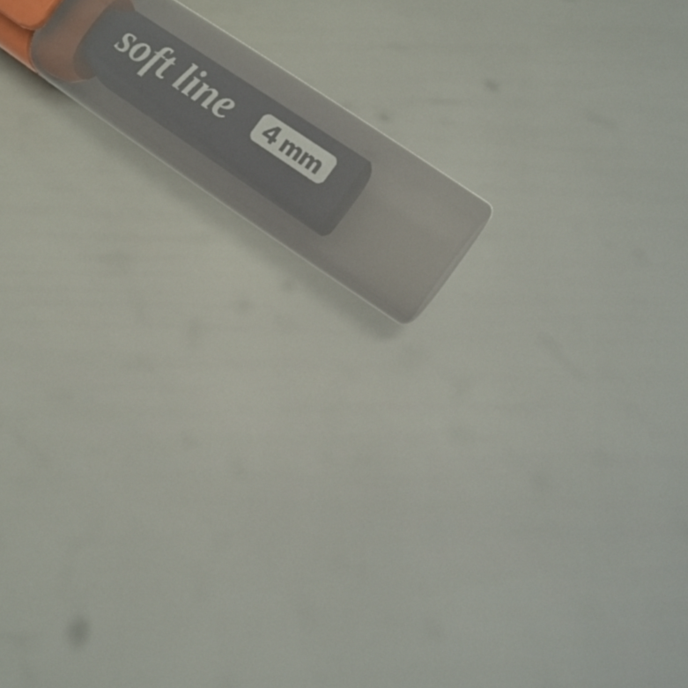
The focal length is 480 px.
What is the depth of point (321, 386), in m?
0.079
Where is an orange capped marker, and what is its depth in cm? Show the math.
Position in the image: (228, 146)
Edge pixels: (214, 198), (295, 76)
Apparent span = sqrt((295 - 214)^2 + (198 - 76)^2) = 146 px
Real span: about 2.4 cm
Distance = focal length * real span / apparent span = 480 * 2.4 / 146 = 7.9 cm
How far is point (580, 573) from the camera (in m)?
0.072
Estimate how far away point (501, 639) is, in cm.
6.8
